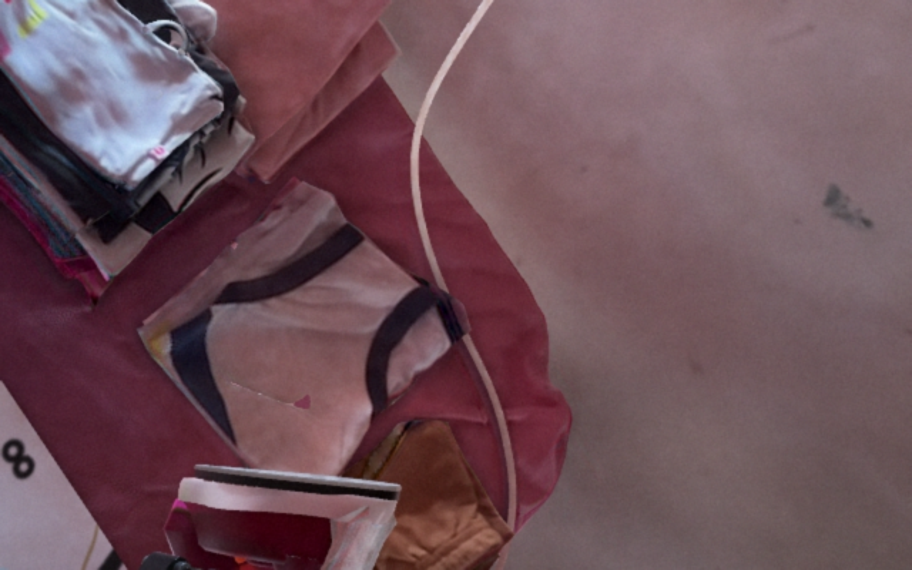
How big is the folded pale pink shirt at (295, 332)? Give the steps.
True size ≈ 17.9 cm
Edges: (215, 260), (383, 411)
Apparent size = sqrt((383 - 215)^2 + (411 - 260)^2) = 226 px
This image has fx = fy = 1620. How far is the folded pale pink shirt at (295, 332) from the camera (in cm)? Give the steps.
Distance from the camera = focal length * true size / apparent size = 1620 * 17.9 / 226 = 128.3 cm
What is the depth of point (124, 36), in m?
1.178
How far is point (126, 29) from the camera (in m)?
1.181
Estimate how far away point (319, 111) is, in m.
1.327
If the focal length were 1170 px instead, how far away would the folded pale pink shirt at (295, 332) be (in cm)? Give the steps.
Distance from the camera = focal length * true size / apparent size = 1170 * 17.9 / 226 = 92.7 cm
